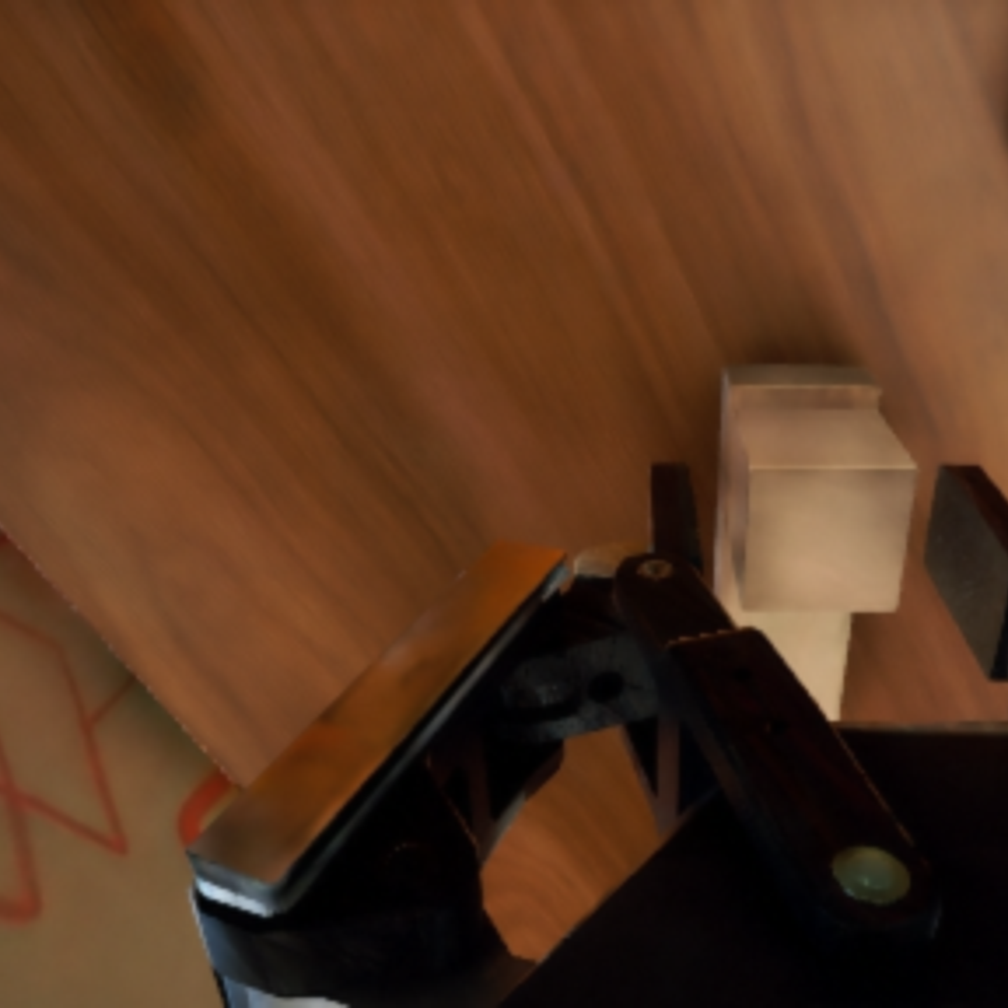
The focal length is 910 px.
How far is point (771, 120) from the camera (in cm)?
16.8
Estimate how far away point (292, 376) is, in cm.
19.1
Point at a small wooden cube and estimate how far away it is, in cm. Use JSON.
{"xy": [848, 547], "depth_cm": 15.7}
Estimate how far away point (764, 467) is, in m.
0.15
